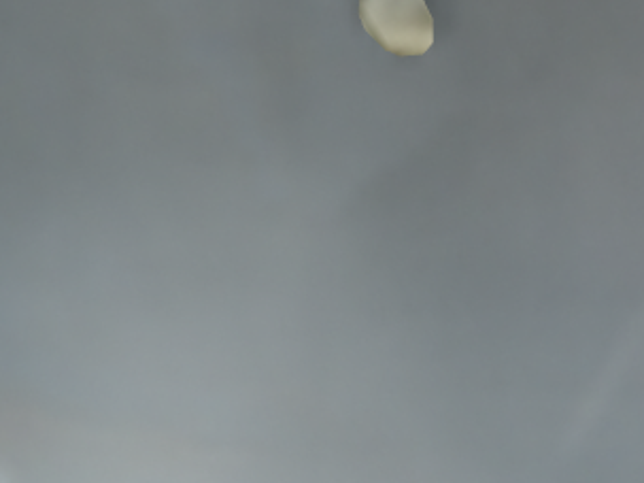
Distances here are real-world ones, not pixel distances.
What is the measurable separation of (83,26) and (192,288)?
0.03m

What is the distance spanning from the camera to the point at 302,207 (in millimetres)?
142

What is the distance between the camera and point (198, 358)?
14.9 centimetres

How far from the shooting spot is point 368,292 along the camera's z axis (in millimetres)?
146

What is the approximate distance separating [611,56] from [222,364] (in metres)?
0.04

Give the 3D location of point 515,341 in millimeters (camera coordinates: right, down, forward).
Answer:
(18, 9, 150)

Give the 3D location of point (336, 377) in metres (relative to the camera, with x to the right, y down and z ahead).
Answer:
(0.001, 0.013, 0.150)

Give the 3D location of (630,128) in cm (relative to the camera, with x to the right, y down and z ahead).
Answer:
(2.6, -1.0, 14.0)

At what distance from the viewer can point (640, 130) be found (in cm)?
14.0

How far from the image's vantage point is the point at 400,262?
145 mm

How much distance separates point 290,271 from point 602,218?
0.03 metres

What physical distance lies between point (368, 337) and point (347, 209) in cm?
1.3

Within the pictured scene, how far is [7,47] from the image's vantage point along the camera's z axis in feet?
0.44

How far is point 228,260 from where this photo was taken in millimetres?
144

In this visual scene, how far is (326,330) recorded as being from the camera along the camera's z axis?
0.486ft

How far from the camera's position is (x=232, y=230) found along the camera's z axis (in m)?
0.14

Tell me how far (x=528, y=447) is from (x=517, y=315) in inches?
0.59
